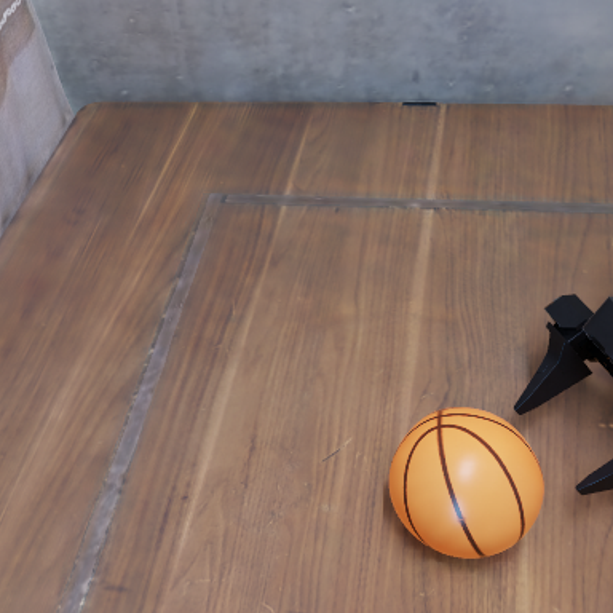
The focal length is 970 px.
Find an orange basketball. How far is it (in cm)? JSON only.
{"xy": [450, 479], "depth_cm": 72.8}
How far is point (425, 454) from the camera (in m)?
0.747
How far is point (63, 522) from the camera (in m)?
0.879
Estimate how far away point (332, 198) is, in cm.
118.4
